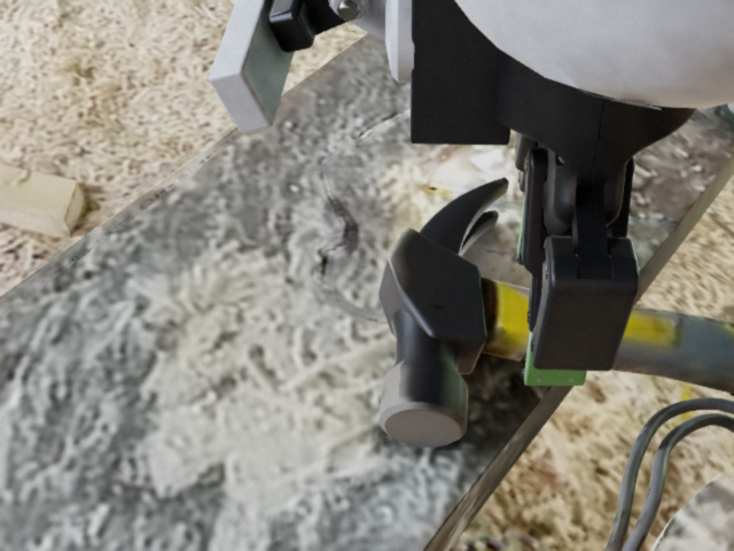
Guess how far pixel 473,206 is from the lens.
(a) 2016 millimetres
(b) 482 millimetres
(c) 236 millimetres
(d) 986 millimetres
b
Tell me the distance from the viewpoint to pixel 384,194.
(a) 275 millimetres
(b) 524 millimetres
b
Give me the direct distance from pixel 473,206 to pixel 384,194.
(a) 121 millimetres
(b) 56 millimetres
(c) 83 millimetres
b
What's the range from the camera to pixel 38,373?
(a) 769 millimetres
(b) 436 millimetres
b
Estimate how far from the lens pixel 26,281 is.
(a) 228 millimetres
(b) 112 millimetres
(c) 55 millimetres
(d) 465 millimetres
d
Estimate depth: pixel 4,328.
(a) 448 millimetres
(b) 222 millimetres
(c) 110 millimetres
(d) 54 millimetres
a
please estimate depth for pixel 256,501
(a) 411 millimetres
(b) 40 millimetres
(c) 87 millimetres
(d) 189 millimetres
a
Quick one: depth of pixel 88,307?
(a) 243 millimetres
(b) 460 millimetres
b
